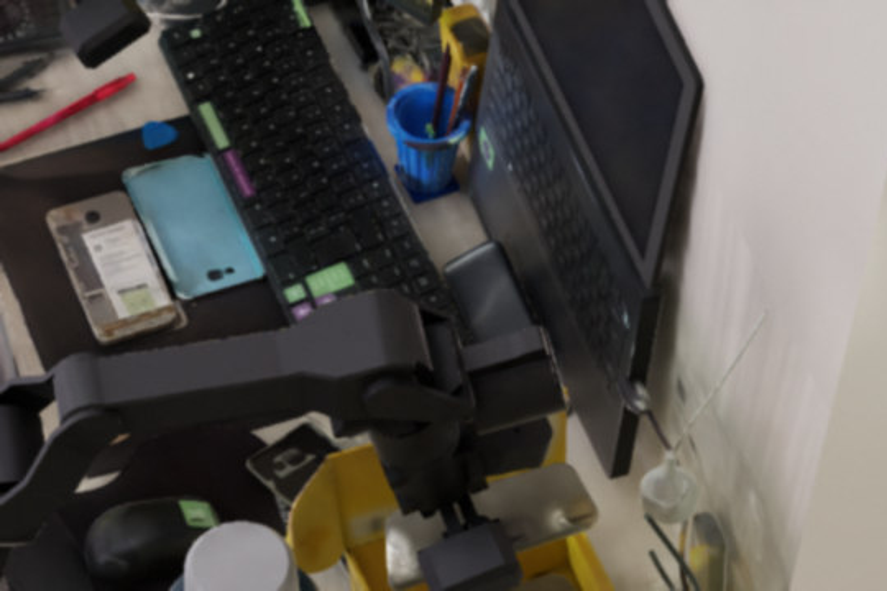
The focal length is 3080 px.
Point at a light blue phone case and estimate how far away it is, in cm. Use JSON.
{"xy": [193, 201], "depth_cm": 255.2}
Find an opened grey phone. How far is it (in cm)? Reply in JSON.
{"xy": [69, 229], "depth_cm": 252.0}
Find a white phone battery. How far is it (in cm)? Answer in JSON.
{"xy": [114, 270], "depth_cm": 249.6}
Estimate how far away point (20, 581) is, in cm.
231.6
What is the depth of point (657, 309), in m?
2.224
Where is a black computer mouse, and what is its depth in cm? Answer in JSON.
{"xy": [176, 524], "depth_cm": 232.0}
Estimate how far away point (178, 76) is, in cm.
261.4
